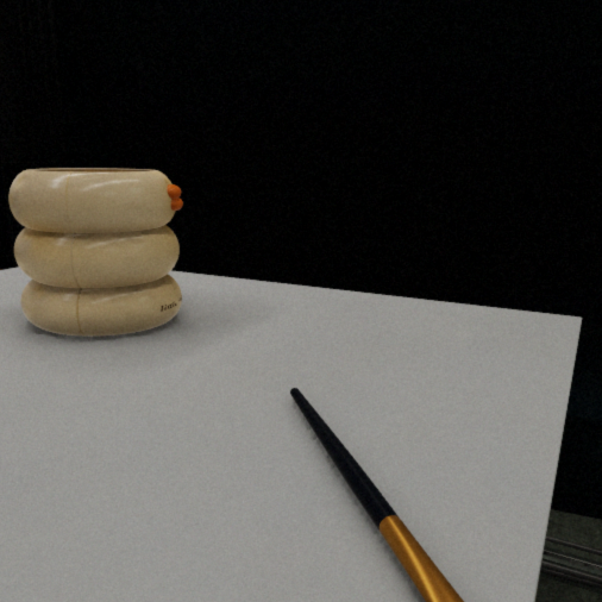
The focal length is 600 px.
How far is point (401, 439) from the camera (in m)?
0.239
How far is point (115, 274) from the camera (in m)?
0.353
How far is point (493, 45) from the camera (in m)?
1.108
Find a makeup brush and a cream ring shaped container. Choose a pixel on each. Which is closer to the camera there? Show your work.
Makeup brush: at (362, 486), depth ≈ 19.2 cm
Cream ring shaped container: at (107, 276), depth ≈ 35.2 cm
Depths: 19.2 < 35.2
Answer: makeup brush
